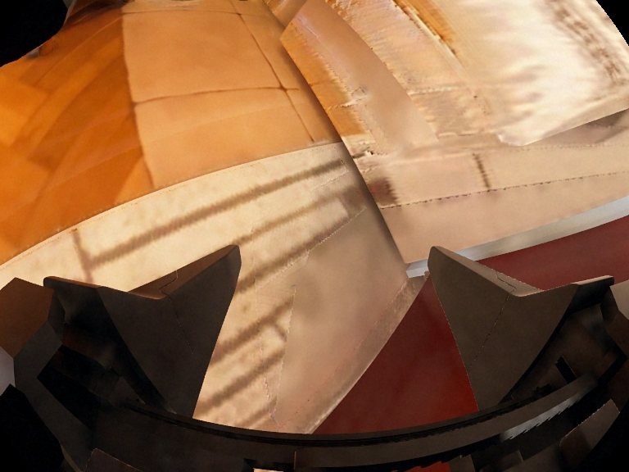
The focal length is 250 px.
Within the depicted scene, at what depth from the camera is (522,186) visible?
257 mm

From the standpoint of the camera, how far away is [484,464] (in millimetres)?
25

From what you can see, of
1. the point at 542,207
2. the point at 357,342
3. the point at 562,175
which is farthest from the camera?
the point at 357,342

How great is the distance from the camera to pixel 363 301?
1.338ft

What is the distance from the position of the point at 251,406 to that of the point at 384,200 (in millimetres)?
385

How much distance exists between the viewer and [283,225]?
14.14 inches

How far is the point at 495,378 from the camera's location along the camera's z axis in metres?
0.058

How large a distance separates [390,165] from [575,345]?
0.398 m

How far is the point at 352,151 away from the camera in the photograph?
44.0 cm

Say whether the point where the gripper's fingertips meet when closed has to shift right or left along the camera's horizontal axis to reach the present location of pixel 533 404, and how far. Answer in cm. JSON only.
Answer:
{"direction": "right", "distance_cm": 2.8}

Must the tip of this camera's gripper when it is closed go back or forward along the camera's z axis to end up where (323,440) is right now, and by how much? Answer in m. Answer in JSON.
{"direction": "back", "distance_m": 0.074}

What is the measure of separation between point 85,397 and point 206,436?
0.113ft

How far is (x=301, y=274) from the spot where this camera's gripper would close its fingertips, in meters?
0.250

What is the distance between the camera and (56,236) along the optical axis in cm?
17.8

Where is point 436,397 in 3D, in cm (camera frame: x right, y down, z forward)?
(11.8, 15.5, 19.0)

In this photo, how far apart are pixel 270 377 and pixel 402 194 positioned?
0.344 meters

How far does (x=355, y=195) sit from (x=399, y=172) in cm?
10.0

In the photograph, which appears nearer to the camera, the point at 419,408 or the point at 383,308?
the point at 419,408

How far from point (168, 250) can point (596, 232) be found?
0.557 metres

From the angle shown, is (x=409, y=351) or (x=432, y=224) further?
(x=432, y=224)

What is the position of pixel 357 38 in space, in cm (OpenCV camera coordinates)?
(7.2, -33.0, 32.9)

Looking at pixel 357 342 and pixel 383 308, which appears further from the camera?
pixel 383 308

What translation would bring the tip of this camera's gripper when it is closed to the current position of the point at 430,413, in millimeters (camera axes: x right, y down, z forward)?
(97, 154, 66)

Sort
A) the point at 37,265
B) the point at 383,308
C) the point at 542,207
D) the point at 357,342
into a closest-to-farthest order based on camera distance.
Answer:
the point at 37,265, the point at 542,207, the point at 357,342, the point at 383,308

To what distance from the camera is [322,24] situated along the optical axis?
355 mm

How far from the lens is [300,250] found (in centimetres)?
36.5

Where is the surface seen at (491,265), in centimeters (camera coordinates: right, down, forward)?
(27.4, 4.6, 32.3)
